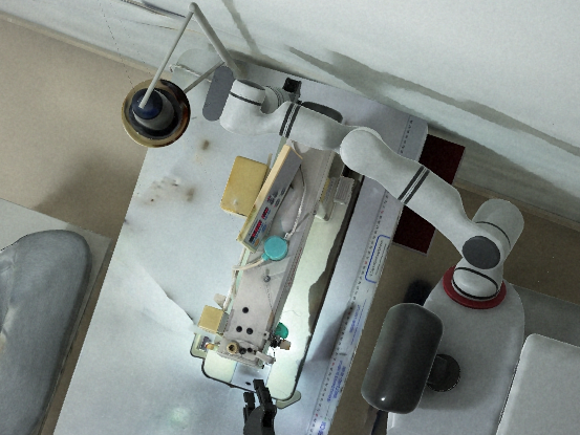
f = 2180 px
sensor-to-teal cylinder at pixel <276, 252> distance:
12.6 feet.
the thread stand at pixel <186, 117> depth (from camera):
13.0 feet.
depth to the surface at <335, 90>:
13.5 feet.
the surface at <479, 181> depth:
15.5 feet.
